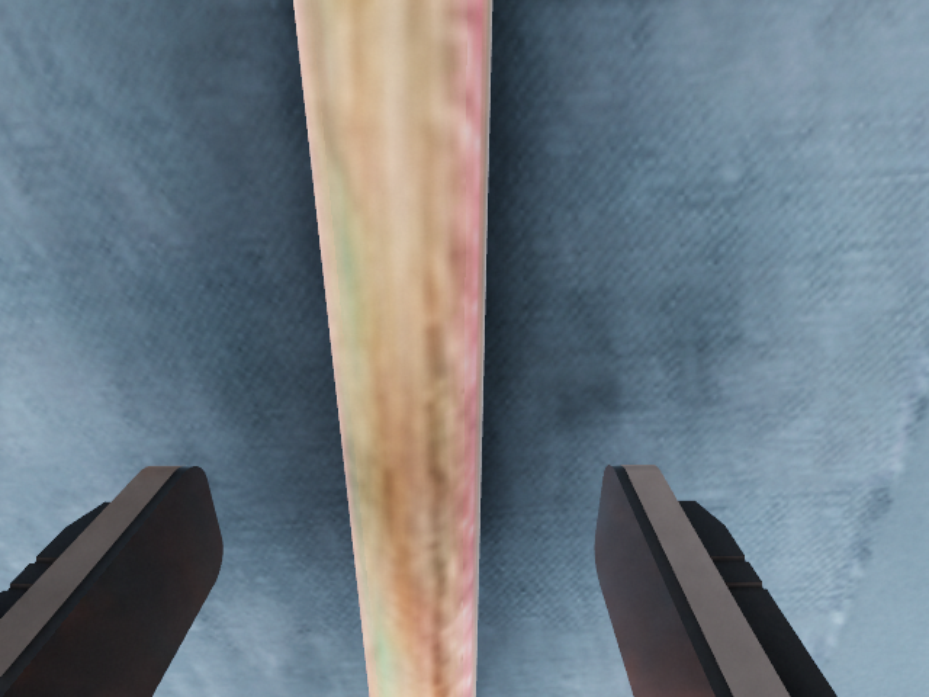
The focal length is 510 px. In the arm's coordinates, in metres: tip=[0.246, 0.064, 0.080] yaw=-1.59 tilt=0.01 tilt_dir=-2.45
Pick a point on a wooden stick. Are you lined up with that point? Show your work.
Wooden stick: pixel (401, 349)
Spot straight below the gripper: (409, 494)
Offset right in the picture ≈ 0.000 m
Offset up in the picture ≈ 0.026 m
Picture right, in the arm's axes = (cos(yaw), sin(yaw)) = (cos(-1.59), sin(-1.59)) = (-0.019, -1.000)
Picture up, in the arm's axes = (-sin(yaw), cos(yaw)) = (1.000, -0.019)
Move = offset right * picture right + offset up * picture up = 0.000 * (-0.019, -1.000) + 0.026 * (1.000, -0.019) = (0.026, 0.000) m
New position = tip + move = (0.246, 0.064) + (0.026, 0.000) = (0.272, 0.064) m
Length of the move = sqrt(0.026^2 + 0.000^2) = 0.026 m
Lined up (within 0.02 m)? 0.026 >= 0.02, so no
